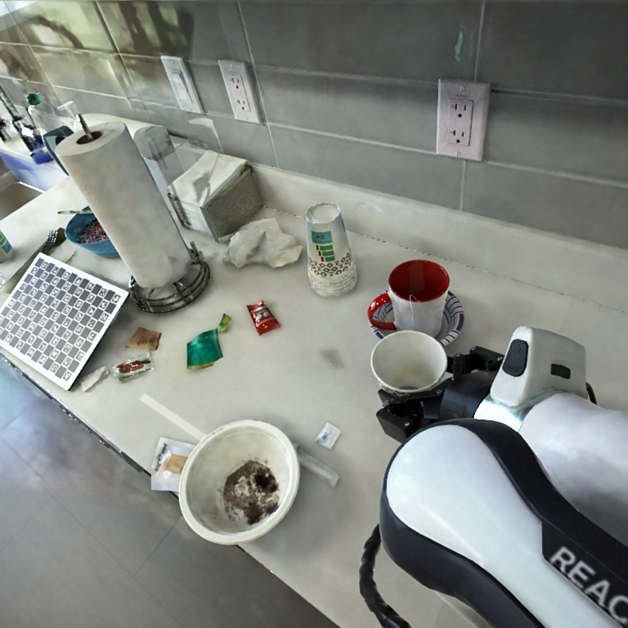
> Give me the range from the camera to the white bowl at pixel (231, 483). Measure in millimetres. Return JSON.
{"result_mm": 613}
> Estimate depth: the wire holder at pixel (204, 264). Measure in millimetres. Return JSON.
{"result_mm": 909}
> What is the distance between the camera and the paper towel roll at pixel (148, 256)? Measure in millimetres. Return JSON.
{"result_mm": 791}
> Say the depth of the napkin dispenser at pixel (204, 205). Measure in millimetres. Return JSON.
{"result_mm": 902}
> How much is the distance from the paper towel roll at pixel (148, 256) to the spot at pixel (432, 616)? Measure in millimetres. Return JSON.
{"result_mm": 684}
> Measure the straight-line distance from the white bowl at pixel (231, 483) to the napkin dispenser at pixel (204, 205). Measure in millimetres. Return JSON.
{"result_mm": 554}
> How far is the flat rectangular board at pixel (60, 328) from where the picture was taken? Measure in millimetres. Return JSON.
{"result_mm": 834}
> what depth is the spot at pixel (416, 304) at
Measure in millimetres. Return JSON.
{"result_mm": 631}
